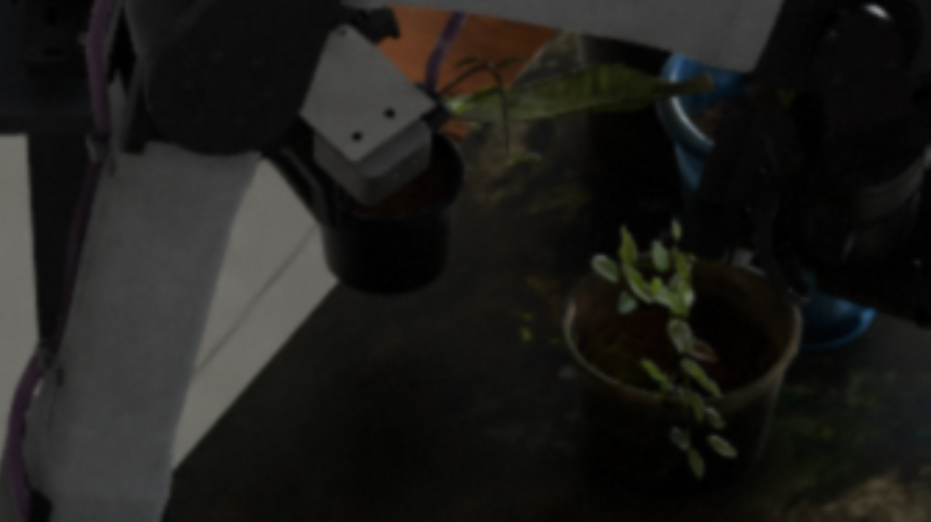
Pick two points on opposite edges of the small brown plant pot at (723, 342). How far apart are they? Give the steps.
True size ~ 10.6 cm
Edge pixels: (559, 334), (774, 406)
Size in the image = sqrt((774 - 559)**2 + (406 - 334)**2) = 227 px
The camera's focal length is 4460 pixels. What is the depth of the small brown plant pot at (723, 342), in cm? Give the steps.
Depth = focal length * true size / size in the image = 4460 * 10.6 / 227 = 208.3 cm
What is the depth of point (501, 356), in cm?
220.3
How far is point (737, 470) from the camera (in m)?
2.109
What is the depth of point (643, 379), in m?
2.125
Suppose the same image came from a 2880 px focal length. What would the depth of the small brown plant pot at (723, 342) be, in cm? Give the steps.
Depth = focal length * true size / size in the image = 2880 * 10.6 / 227 = 134.5 cm
